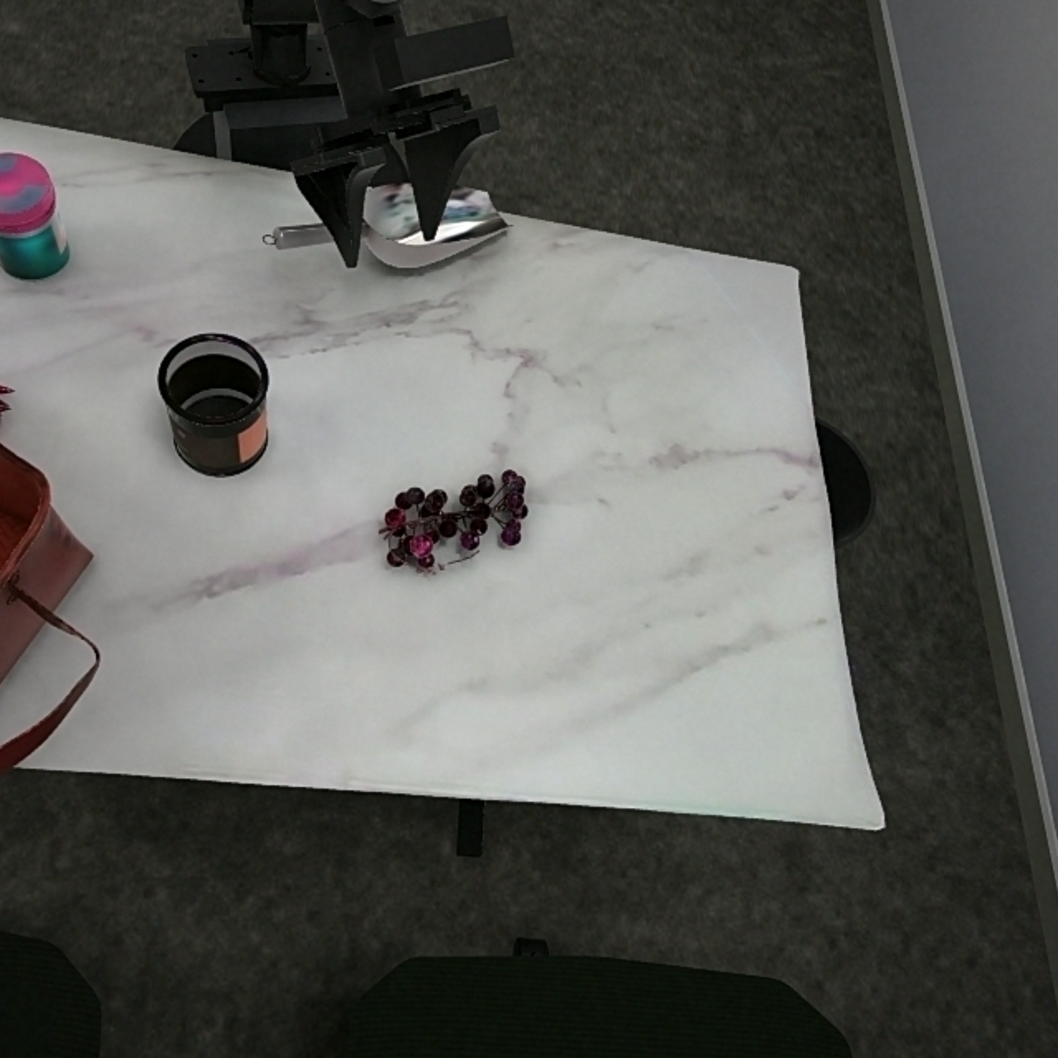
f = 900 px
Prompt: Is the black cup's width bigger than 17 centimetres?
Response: no

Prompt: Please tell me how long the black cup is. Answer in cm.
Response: 12.9 centimetres

